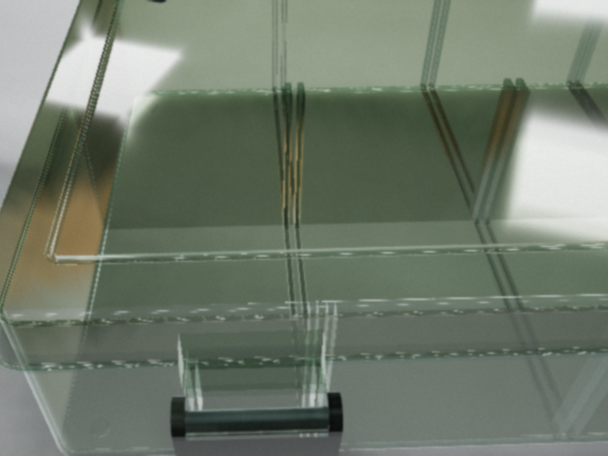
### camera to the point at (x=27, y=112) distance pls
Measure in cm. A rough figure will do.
21 centimeters

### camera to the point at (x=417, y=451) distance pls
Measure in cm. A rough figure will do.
13 centimeters

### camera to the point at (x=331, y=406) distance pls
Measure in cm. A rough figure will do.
10 centimeters

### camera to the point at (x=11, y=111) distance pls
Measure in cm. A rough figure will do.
21 centimeters

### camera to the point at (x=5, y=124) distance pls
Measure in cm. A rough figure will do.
20 centimeters

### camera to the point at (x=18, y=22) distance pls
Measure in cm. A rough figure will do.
25 centimeters

